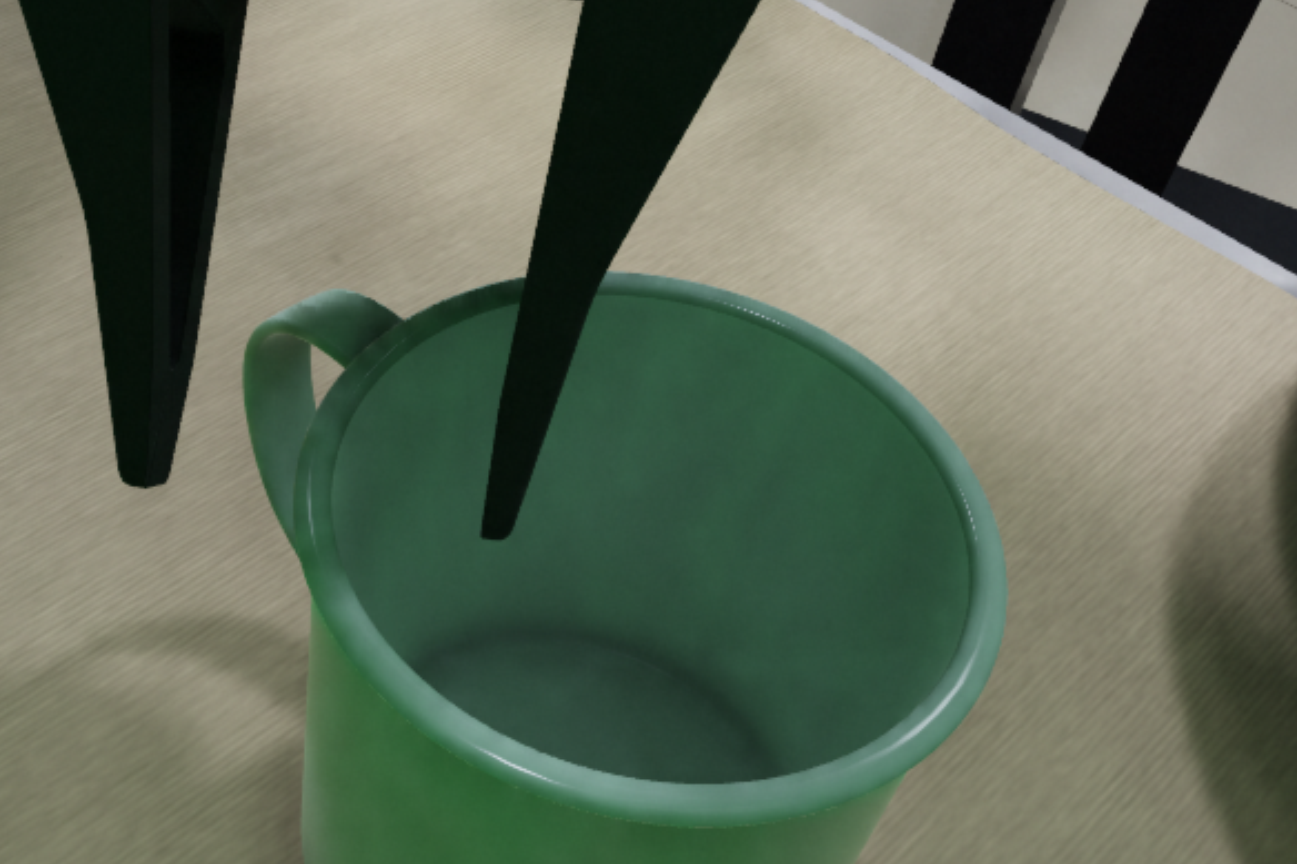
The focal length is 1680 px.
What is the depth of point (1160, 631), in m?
0.311
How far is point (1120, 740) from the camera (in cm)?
29.3
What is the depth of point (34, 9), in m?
0.181
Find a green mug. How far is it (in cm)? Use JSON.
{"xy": [622, 780], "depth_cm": 18.0}
